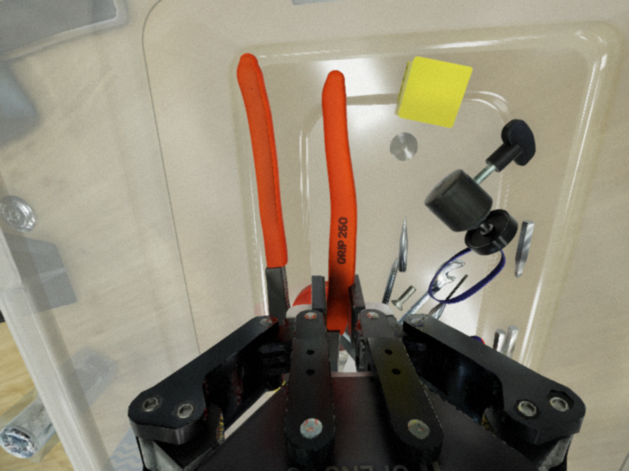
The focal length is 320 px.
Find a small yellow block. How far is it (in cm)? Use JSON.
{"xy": [419, 91], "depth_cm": 16.3}
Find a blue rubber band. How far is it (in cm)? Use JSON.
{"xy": [487, 279], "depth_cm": 21.6}
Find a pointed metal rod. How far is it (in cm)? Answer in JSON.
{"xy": [386, 291], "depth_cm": 23.0}
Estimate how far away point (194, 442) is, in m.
0.087
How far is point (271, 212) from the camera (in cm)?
15.4
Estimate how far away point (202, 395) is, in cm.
9.4
